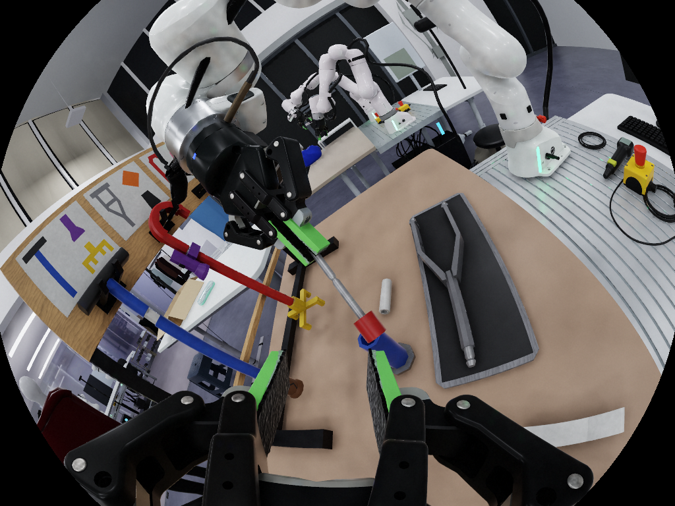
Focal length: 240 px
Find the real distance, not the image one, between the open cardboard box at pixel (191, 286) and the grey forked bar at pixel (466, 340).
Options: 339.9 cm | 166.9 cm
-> 166.9 cm
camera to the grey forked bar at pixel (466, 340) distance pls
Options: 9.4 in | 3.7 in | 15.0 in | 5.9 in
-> 9.4 in
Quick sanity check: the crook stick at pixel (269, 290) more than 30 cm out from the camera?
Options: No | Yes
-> Yes
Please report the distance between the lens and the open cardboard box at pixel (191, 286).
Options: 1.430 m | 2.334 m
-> 1.430 m
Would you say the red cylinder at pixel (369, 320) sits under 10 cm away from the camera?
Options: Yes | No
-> No
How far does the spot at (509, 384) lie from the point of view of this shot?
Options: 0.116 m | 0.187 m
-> 0.187 m
